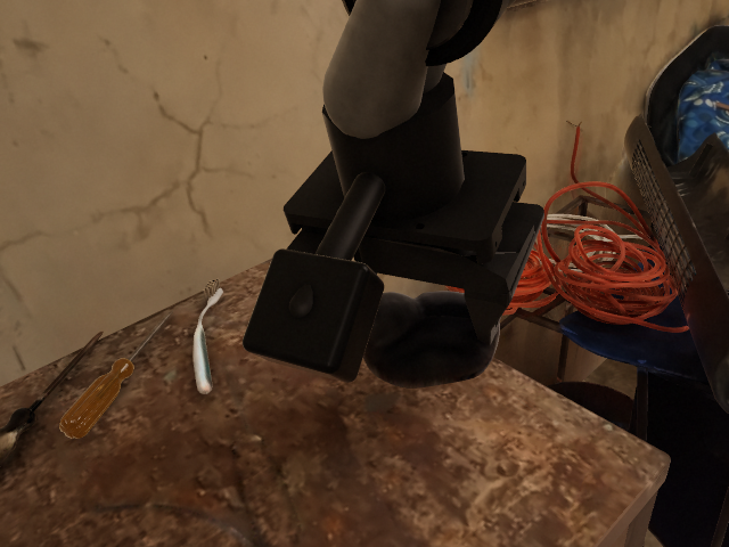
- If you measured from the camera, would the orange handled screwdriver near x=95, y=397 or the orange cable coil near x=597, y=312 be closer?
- It's the orange handled screwdriver.
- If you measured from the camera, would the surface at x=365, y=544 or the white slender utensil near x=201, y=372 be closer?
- It's the surface at x=365, y=544.
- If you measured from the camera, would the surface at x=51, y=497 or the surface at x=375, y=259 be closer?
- It's the surface at x=375, y=259.
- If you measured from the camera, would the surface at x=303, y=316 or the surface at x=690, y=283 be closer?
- It's the surface at x=303, y=316.
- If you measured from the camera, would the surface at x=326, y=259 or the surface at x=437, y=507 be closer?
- It's the surface at x=326, y=259.
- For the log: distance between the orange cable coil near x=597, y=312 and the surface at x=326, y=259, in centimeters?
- Somewhere around 46.0 cm.
